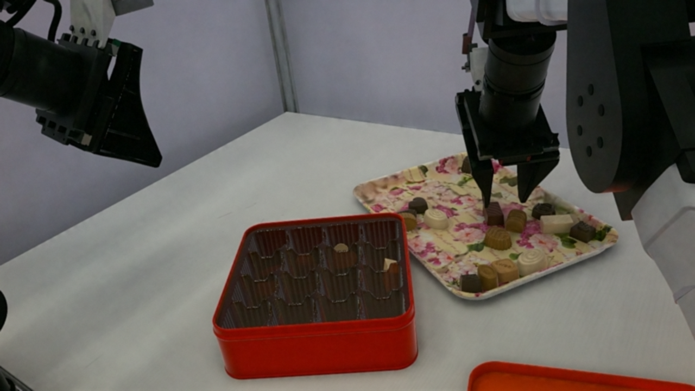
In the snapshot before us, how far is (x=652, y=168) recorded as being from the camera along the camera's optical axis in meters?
0.217

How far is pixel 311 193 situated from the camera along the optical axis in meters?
0.831

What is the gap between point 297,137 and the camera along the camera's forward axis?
1.036m

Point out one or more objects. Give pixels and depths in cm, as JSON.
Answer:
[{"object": "red chocolate box", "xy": [264, 351], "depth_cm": 49.9}, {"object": "caramel ridged chocolate", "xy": [513, 218], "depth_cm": 66.3}, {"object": "white swirl chocolate", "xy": [435, 218], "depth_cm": 69.4}, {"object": "dark rectangular chocolate", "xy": [491, 215], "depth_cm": 68.1}, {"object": "white rectangular chocolate", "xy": [562, 226], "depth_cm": 65.0}]

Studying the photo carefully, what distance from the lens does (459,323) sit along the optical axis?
0.548 m

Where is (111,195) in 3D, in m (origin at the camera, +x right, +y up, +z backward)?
(-0.382, 0.000, -0.898)

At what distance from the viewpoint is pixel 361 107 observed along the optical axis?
1110 millimetres

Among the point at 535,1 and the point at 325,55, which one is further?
the point at 325,55

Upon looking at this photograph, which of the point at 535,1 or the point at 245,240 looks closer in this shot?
the point at 535,1

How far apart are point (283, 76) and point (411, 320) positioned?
781 millimetres

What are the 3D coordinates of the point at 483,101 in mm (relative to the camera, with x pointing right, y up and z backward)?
(135, 94, -551)

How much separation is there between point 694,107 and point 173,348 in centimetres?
51.0

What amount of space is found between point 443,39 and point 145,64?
1.629 feet

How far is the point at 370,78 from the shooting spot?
106.5 cm

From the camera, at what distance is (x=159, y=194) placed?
89.1 centimetres

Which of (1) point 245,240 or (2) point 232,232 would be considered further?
(2) point 232,232

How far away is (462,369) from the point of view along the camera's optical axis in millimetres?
496

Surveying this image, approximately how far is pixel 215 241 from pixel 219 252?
0.030m
